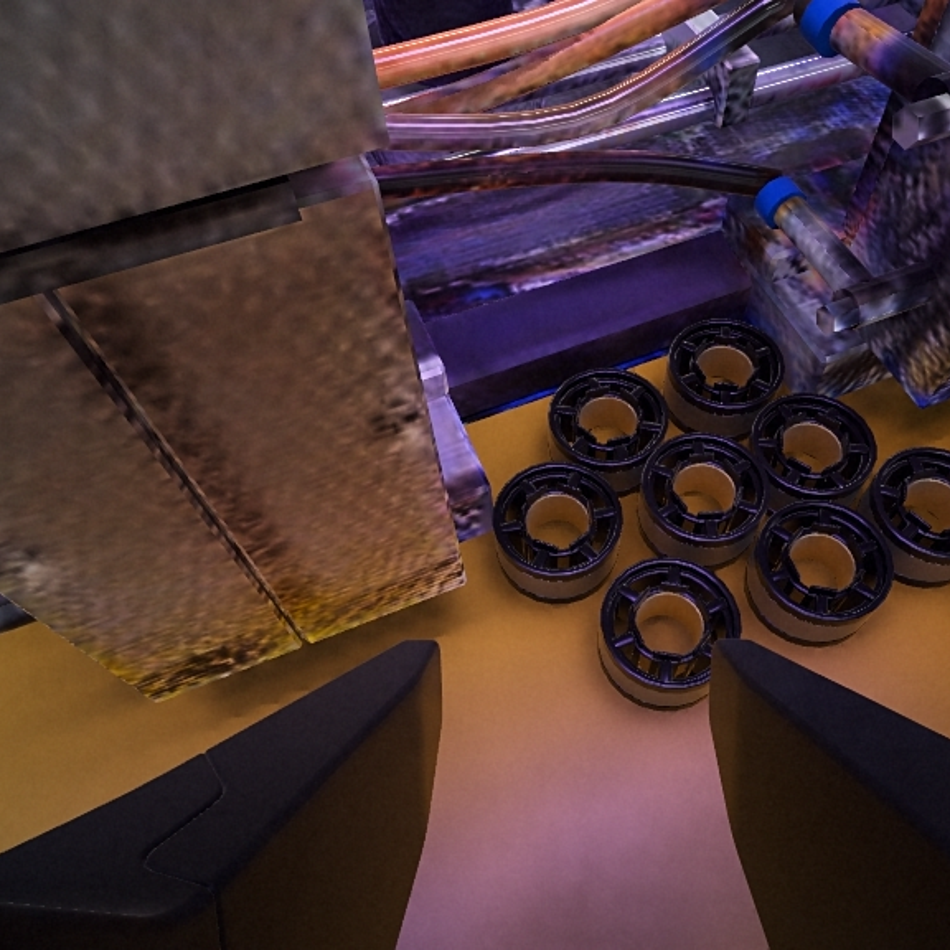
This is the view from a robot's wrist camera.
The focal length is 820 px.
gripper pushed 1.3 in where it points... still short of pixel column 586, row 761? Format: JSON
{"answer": true}
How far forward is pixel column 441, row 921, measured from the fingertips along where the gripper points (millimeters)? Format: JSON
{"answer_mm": 28}
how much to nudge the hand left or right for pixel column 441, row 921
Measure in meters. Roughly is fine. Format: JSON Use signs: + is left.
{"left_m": 0.02}
